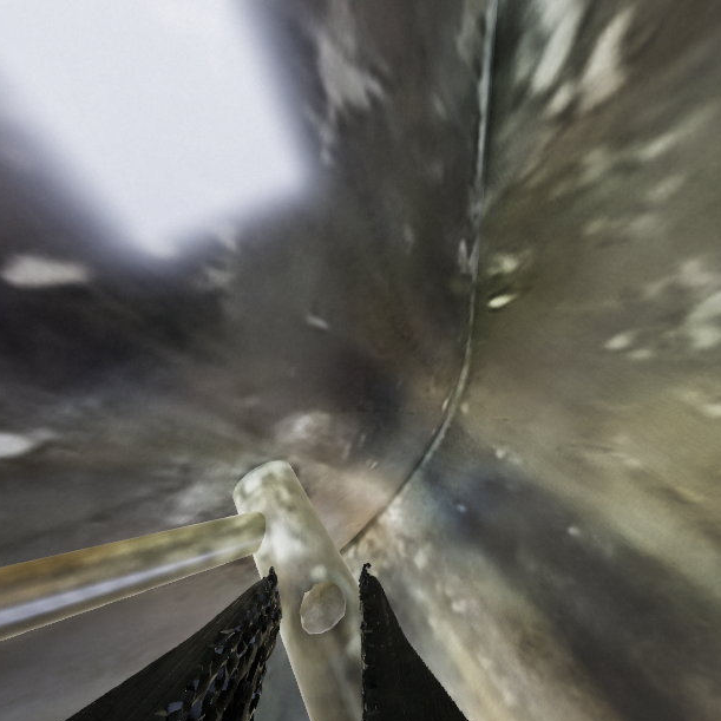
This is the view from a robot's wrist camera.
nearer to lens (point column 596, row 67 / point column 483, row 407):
Point column 596, row 67
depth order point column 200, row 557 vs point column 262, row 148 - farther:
Point column 200, row 557
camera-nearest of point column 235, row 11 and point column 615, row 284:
Point column 235, row 11
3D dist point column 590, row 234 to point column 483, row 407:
15.4 centimeters
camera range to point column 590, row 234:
11.9 centimeters
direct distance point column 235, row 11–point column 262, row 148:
2.7 centimeters
